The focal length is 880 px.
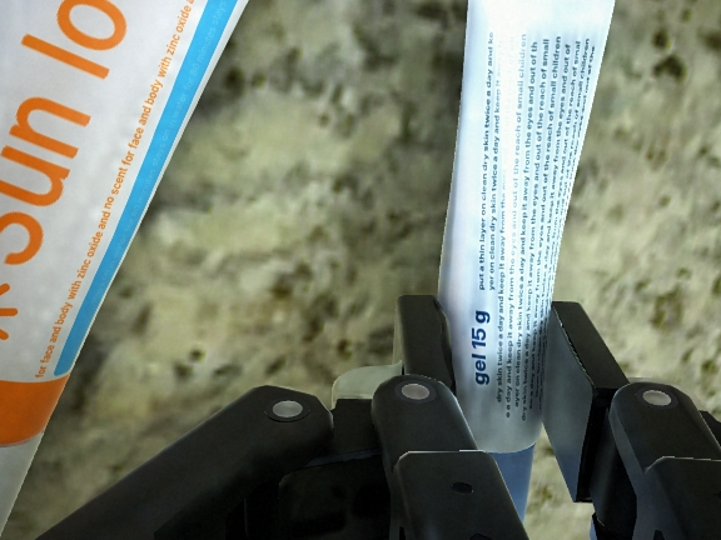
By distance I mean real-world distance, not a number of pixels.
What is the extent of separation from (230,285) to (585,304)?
8.5cm

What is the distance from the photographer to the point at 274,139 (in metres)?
0.175

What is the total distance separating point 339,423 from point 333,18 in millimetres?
83

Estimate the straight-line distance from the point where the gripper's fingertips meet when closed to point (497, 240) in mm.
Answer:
27

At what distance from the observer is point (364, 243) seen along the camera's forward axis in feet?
0.618

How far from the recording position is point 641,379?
0.474 ft

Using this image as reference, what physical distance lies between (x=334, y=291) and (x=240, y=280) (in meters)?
0.021

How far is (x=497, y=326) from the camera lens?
6.19 inches

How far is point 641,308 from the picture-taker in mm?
214

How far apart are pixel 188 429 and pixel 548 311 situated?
0.083 m

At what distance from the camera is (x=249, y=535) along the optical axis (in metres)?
0.124

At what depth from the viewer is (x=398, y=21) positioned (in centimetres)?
17.3

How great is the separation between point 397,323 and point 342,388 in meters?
0.030

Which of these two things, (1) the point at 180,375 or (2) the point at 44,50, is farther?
(1) the point at 180,375

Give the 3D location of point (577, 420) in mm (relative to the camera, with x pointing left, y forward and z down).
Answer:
(-35, 142, 25)

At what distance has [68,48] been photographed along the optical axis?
0.448 ft

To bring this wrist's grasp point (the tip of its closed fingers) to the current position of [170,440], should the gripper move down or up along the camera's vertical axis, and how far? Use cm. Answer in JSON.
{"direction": "down", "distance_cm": 2.3}

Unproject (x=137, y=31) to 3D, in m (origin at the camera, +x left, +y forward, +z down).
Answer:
(0.035, 0.139, -0.038)

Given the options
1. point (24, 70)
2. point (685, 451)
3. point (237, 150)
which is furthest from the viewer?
point (237, 150)

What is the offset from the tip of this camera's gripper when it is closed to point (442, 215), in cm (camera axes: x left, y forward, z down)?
(0.7, 1.8, -2.6)

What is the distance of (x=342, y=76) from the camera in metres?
0.174

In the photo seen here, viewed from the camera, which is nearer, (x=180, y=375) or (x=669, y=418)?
(x=669, y=418)

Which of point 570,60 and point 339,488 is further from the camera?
point 570,60

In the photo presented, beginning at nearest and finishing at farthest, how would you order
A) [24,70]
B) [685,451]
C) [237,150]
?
[685,451], [24,70], [237,150]

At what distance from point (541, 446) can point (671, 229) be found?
0.063m

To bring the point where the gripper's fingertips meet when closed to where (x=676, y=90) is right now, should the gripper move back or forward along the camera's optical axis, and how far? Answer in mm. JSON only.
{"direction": "forward", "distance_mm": 22}

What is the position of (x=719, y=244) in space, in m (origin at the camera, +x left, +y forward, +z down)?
(-0.088, 0.213, -0.006)
